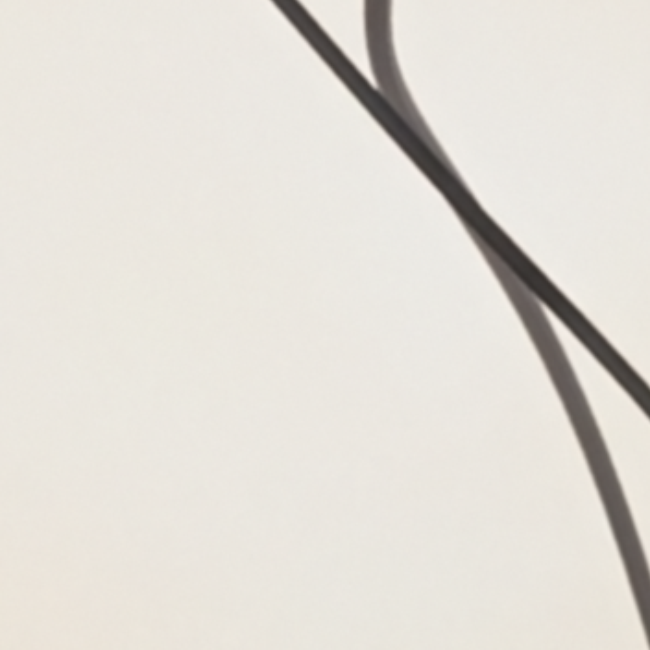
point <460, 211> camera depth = 1.29 meters.
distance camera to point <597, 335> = 1.28 meters.
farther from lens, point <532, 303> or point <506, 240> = Point <532, 303>.
